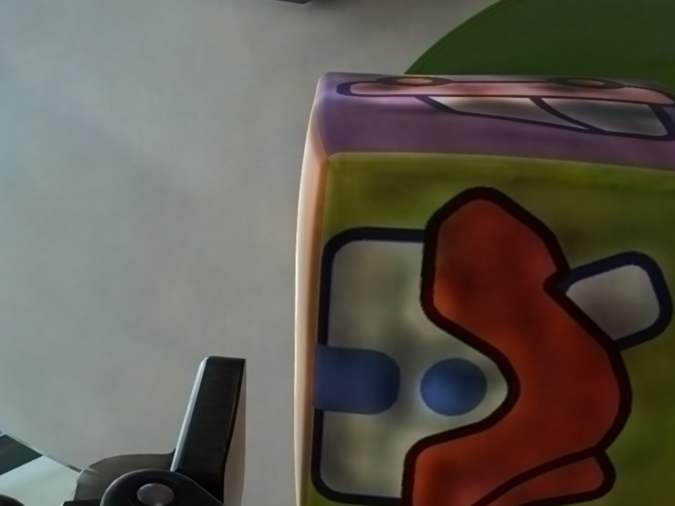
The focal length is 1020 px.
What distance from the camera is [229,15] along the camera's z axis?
1.174 ft

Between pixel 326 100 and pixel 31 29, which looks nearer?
pixel 326 100

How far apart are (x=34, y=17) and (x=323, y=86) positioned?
23.5cm

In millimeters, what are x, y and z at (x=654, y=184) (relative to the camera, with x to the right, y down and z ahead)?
(49, -11, 160)

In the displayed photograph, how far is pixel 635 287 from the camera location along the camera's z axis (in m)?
0.164

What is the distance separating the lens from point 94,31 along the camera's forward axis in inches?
15.42

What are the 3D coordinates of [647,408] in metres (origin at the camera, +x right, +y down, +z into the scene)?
(0.052, 0.026, 0.172)

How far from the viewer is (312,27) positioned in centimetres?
34.1

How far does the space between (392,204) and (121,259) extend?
0.263m

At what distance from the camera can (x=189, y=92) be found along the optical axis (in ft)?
1.224

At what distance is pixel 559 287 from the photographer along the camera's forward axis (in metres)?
0.165

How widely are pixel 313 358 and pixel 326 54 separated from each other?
0.619ft

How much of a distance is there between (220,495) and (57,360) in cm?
33.4

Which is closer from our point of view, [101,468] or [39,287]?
[101,468]

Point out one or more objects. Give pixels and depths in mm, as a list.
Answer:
- colorful plush cube (618, 398): 171 mm

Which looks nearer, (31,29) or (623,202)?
(623,202)

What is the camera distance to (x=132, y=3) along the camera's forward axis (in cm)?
37.9

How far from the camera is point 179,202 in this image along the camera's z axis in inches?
15.16
